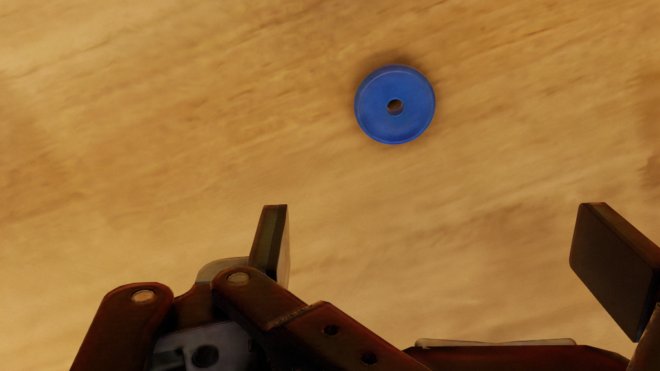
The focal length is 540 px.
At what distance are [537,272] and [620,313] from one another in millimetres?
171

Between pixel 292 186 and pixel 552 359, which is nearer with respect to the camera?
pixel 552 359

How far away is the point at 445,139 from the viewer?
10.52 inches

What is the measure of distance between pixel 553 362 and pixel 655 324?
0.060 ft

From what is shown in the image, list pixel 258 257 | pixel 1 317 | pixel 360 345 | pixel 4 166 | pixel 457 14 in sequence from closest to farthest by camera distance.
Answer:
pixel 360 345 < pixel 258 257 < pixel 457 14 < pixel 4 166 < pixel 1 317

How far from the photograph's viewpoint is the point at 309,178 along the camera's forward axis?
0.275 m

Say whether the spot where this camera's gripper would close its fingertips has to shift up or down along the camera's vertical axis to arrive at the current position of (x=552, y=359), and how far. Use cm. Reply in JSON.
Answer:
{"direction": "down", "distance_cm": 2.1}

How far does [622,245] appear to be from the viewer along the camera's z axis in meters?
0.133

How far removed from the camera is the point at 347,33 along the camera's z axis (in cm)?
24.7

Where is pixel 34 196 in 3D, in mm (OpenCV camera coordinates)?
(-153, 6, 278)

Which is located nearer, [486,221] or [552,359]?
[552,359]

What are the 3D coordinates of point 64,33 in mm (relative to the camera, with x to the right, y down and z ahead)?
(-122, -70, 246)

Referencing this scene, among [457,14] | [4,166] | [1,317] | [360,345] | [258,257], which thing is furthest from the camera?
[1,317]

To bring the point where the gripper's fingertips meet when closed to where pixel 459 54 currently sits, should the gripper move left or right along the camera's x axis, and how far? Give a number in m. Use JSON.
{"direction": "right", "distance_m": 0.030}

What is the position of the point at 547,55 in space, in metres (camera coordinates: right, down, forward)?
(0.102, -0.061, 0.251)

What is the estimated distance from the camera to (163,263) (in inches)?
11.60

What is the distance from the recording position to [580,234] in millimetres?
154

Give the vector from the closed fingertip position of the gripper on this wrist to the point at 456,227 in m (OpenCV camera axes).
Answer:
(0.038, 0.013, 0.117)

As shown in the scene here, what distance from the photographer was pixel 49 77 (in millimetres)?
254

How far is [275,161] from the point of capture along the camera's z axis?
27.1 cm

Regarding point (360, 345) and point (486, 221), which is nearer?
point (360, 345)

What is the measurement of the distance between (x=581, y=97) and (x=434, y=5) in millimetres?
86

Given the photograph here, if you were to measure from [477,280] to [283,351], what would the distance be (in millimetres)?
229

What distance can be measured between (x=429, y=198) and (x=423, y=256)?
3.5 centimetres

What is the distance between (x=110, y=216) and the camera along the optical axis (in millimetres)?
283

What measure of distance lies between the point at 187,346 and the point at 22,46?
205 millimetres

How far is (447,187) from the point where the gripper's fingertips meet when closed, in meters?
0.112
